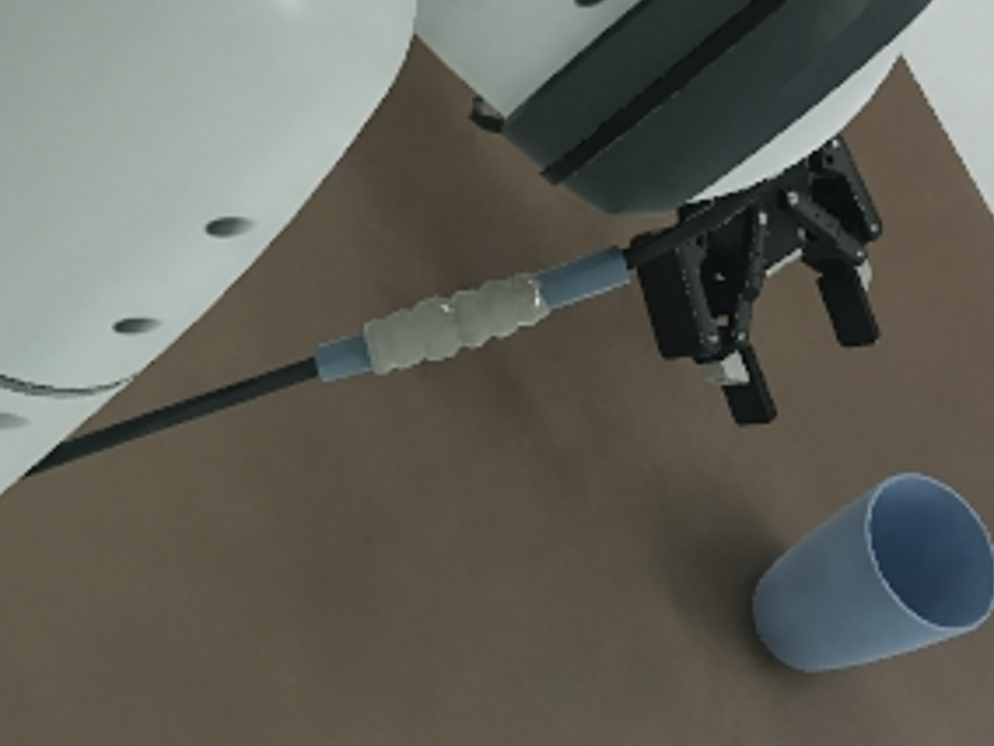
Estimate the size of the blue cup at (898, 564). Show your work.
Real size ≈ 12.0 cm
Endpoints: (752, 613), (986, 535)
Size in the image = √((986 − 752)² + (613 − 535)²) = 247 px
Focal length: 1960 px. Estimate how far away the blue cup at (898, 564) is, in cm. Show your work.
Distance = focal length × real size / size in the image = 1960 × 12.0 / 247 = 95.2 cm
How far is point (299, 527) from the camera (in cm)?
89.8
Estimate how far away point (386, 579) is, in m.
0.91
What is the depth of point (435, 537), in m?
0.93
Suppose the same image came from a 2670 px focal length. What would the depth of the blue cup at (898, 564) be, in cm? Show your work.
Distance = focal length × real size / size in the image = 2670 × 12.0 / 247 = 129.7 cm
